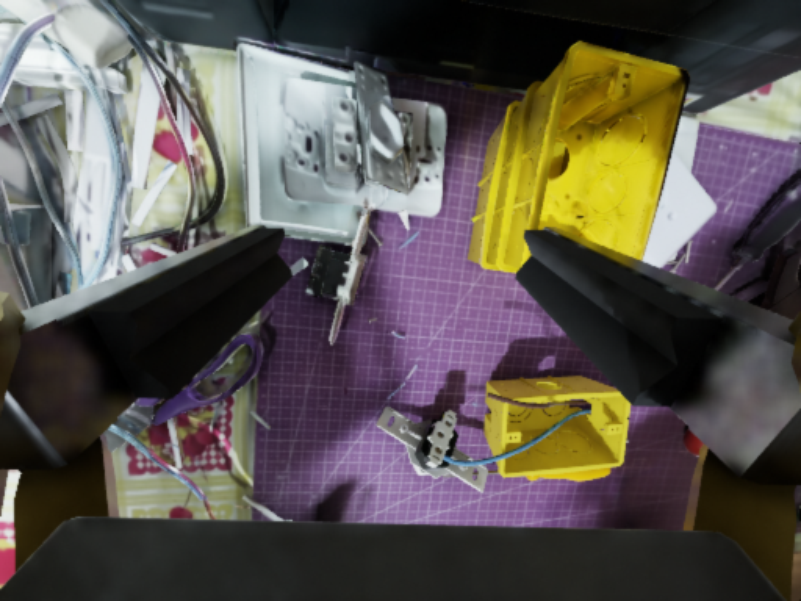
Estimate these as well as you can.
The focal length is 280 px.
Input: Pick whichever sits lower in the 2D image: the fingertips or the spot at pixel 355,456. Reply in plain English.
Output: The spot at pixel 355,456 is lower in the 2D image.
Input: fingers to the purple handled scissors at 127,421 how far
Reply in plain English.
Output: Straight-line range from the fingertips to the purple handled scissors: 25 cm.
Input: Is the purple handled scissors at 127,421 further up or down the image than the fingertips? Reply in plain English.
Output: In the image, the purple handled scissors at 127,421 appears further down.
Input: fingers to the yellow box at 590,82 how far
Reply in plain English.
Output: Straight-line range from the fingertips to the yellow box at 590,82: 13 cm.
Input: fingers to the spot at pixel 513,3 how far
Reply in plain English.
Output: Straight-line range from the fingertips to the spot at pixel 513,3: 14 cm.
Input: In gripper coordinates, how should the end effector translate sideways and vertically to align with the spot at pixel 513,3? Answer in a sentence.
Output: The gripper should go 5 cm to the right and 10 cm up.
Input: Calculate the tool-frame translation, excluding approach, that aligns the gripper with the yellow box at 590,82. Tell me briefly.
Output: Move 9 cm to the right and 7 cm up.
